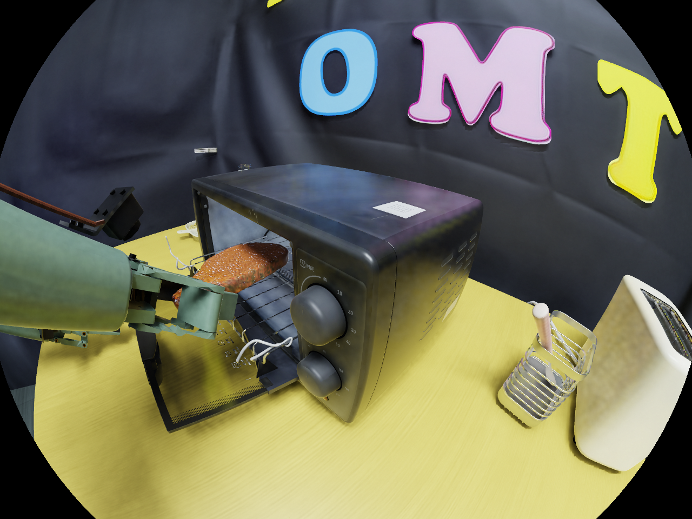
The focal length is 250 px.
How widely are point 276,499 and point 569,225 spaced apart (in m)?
0.713

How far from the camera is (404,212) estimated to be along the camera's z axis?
179 millimetres

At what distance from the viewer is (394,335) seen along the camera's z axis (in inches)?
6.35

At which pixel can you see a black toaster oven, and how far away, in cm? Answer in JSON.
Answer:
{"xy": [379, 234], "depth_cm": 13.8}

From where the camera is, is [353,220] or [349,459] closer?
[353,220]

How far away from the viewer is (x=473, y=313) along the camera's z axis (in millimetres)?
388

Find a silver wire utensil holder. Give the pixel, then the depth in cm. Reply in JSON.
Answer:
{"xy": [532, 400], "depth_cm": 18.1}

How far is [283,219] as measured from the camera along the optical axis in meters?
0.159

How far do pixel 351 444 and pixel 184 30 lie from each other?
148.1 centimetres

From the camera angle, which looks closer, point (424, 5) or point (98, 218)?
point (98, 218)

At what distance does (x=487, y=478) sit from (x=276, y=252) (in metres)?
0.321

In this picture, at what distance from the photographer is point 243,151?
0.984 metres

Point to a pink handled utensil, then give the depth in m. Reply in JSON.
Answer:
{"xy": [540, 310], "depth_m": 0.155}

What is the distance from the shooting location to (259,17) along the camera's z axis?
69.3cm

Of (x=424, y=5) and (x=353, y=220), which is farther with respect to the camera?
(x=424, y=5)

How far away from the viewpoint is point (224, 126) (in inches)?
36.68

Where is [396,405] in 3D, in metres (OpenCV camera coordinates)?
(0.055, 0.160, 0.235)

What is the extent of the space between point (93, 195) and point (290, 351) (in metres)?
1.207

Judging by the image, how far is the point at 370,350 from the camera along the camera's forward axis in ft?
0.461

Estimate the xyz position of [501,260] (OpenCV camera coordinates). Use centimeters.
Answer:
(41.4, 0.4, 57.3)
